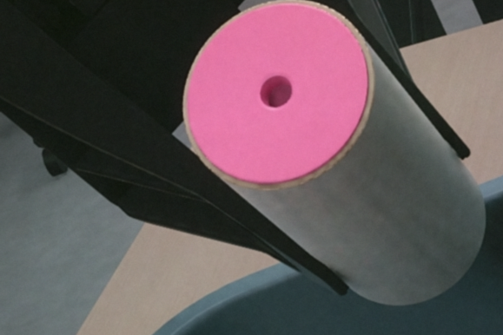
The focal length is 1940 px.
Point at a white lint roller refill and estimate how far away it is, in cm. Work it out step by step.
Pixel: (396, 209)
Edges: (277, 226), (399, 83)
Apparent size = sqrt((399 - 277)^2 + (226 - 83)^2) = 188 px
Actual size ≈ 4.2 cm
Distance = focal length * actual size / apparent size = 1940 * 4.2 / 188 = 43.3 cm
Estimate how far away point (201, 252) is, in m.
1.232
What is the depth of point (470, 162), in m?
1.182
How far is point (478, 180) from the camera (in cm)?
115.7
